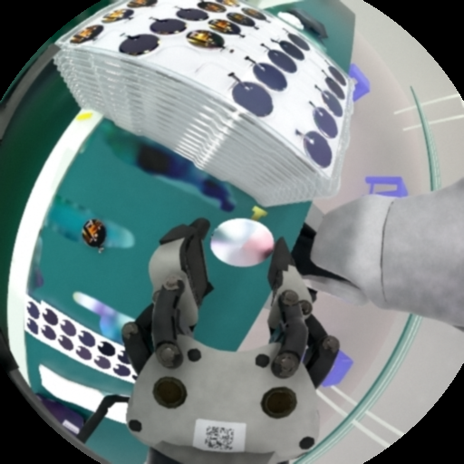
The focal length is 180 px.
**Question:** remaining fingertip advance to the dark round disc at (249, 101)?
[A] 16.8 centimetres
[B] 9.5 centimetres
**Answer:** B

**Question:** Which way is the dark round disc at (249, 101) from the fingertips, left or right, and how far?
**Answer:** right: 0.2 centimetres

